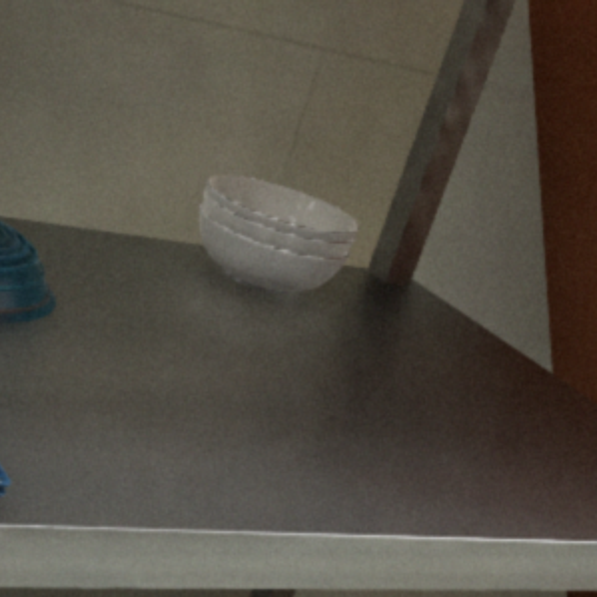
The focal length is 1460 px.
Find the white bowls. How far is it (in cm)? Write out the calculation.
Location: (260, 246)
Edge pixels: (199, 228), (335, 273)
Size in pixels = √((335 − 199)² + (273 − 228)²) = 143 px
Real size ≈ 13.4 cm
Distance from the camera = focal length × real size / size in pixels = 1460 × 13.4 / 143 = 136.8 cm
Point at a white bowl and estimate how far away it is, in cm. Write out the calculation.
Location: (248, 196)
Edge pixels: (208, 183), (357, 233)
Size in pixels = √((357 − 208)² + (233 − 183)²) = 157 px
Real size ≈ 15.3 cm
Distance from the camera = focal length × real size / size in pixels = 1460 × 15.3 / 157 = 142.3 cm
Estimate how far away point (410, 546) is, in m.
0.957
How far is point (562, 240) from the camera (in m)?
1.799
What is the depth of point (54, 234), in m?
1.364
